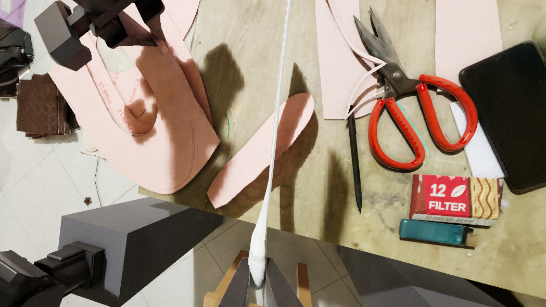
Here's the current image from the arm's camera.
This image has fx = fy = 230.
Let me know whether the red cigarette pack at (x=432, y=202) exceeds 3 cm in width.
yes
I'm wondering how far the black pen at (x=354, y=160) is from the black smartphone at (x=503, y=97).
Best guess: 17.6 cm.
